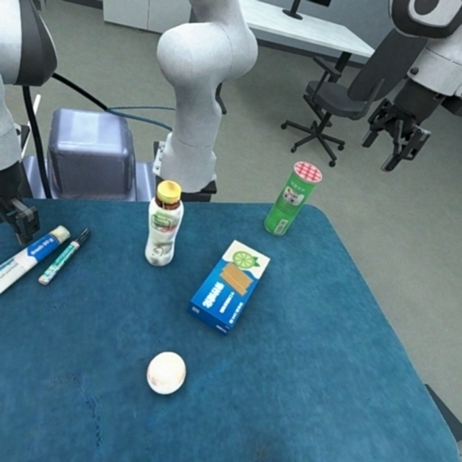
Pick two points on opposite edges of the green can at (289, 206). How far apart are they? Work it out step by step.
Real size ≈ 6.3 cm
Endpoints: (277, 199), (298, 211)
Apparent size = √((298 − 277)² + (211 − 199)²) = 24 px
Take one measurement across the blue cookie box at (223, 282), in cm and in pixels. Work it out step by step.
Real size ≈ 9.4 cm
Endpoints: (210, 274), (248, 298)
Apparent size = √((248 − 210)² + (298 − 274)²) = 45 px
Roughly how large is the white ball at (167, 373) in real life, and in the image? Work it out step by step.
Real size ≈ 6.1 cm
Endpoints: (147, 373), (185, 373)
Apparent size = 185 − 147 = 38 px
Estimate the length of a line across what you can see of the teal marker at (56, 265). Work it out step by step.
Real size ≈ 10.1 cm
Endpoints: (41, 282), (77, 243)
Apparent size = √((77 − 41)² + (282 − 243)²) = 53 px
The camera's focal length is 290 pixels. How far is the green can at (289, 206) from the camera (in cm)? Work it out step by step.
Depth = focal length × real size / apparent size = 290 × 6.3 / 24 = 76.1 cm
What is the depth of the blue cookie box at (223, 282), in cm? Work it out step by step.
Depth = focal length × real size / apparent size = 290 × 9.4 / 45 = 60.6 cm
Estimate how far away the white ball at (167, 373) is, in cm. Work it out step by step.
Depth = focal length × real size / apparent size = 290 × 6.1 / 38 = 46.6 cm
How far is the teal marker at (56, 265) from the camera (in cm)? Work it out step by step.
Depth = focal length × real size / apparent size = 290 × 10.1 / 53 = 55.3 cm
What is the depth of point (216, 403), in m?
0.513
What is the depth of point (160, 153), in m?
0.879
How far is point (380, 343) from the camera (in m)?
0.687
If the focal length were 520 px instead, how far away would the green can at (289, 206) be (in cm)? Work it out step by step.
Depth = focal length × real size / apparent size = 520 × 6.3 / 24 = 136.5 cm
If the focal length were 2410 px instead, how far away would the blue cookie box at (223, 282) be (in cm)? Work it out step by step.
Depth = focal length × real size / apparent size = 2410 × 9.4 / 45 = 503.4 cm
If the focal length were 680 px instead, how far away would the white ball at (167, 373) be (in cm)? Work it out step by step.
Depth = focal length × real size / apparent size = 680 × 6.1 / 38 = 109.2 cm
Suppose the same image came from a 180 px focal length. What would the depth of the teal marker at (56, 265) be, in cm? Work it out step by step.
Depth = focal length × real size / apparent size = 180 × 10.1 / 53 = 34.3 cm
